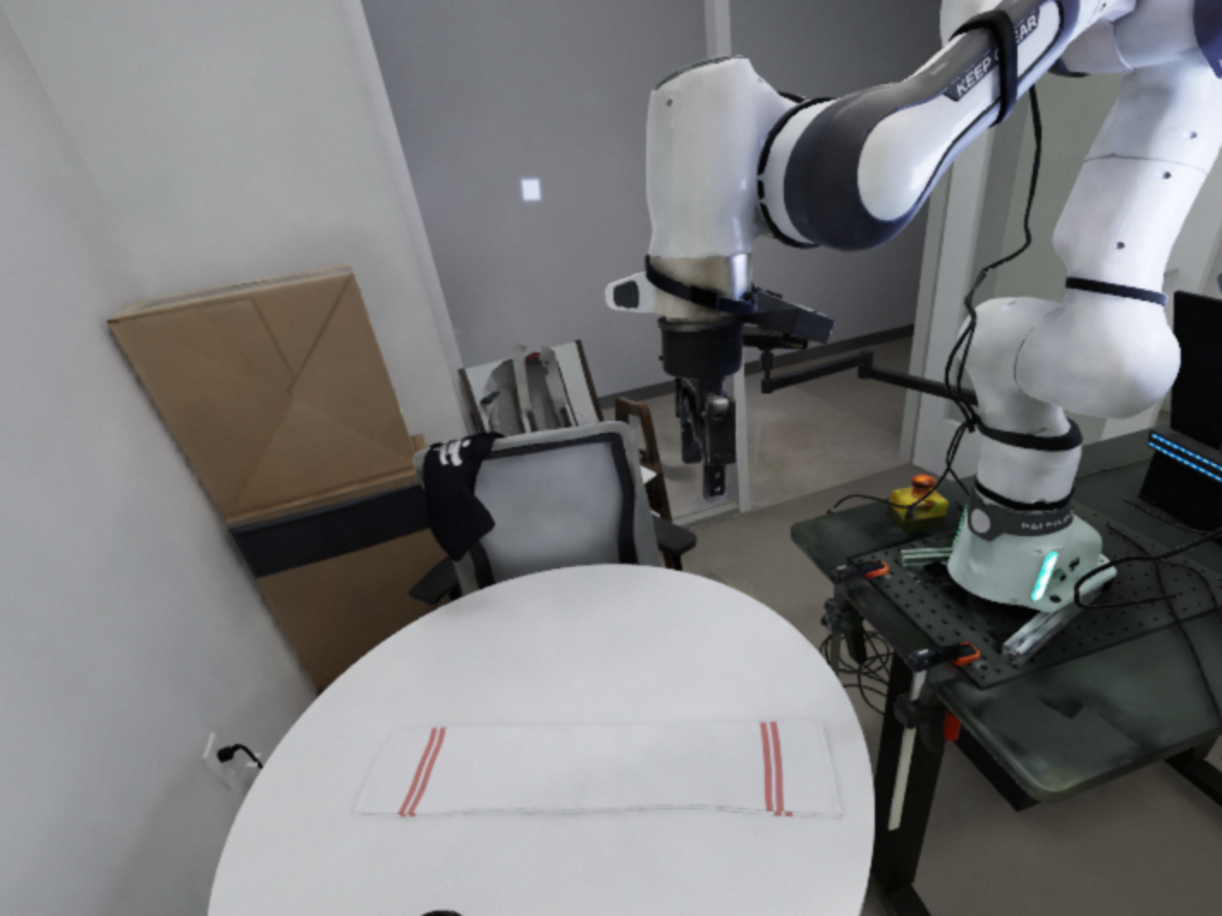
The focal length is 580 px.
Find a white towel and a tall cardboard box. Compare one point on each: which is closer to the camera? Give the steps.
White towel: at (406, 777), depth ~ 85.1 cm
Tall cardboard box: at (305, 360), depth ~ 151.5 cm
Compare the depths: 85.1 < 151.5
Closer to the camera: white towel
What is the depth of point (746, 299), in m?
0.488
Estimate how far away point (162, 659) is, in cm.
119.2
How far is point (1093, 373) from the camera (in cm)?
61.1
